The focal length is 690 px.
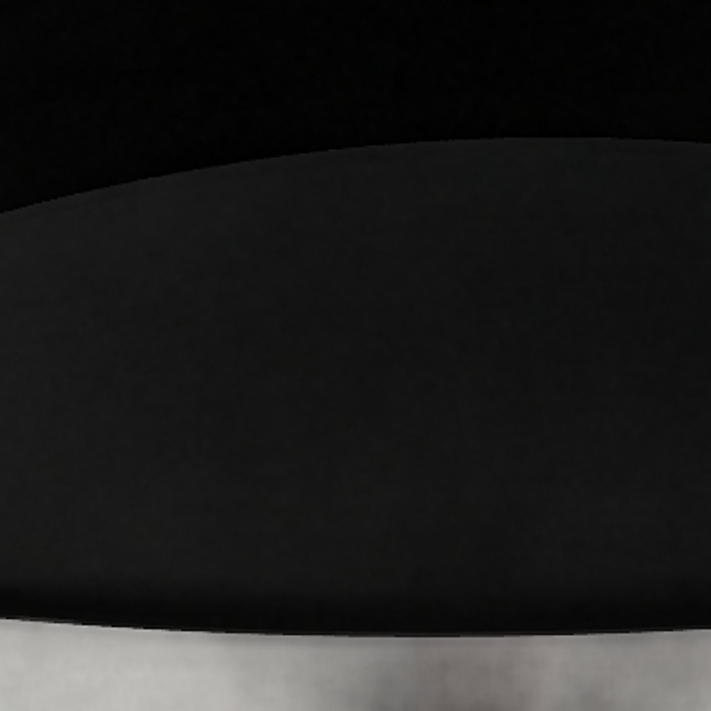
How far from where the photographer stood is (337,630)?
101mm

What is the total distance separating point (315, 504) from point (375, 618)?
20 mm

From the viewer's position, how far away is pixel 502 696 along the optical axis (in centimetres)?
9.0

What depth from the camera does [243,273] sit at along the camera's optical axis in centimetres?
11.9

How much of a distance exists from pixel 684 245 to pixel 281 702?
0.345 ft

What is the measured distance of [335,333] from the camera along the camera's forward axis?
0.11 m

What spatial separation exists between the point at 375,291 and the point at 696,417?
0.06m

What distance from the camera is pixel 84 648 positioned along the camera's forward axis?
0.10 metres

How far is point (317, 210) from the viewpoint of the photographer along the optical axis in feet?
0.40

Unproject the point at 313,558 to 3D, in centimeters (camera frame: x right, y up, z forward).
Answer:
(-0.7, -3.2, 10.4)

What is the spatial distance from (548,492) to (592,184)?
58mm

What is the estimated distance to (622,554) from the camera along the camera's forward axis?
0.333 feet

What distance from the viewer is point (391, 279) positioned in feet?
0.38

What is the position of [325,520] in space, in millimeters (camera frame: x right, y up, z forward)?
(-5, -26, 106)

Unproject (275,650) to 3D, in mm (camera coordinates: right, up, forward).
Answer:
(-12, -43, 94)

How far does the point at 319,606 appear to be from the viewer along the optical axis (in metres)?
0.10

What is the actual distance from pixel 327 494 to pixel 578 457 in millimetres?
41
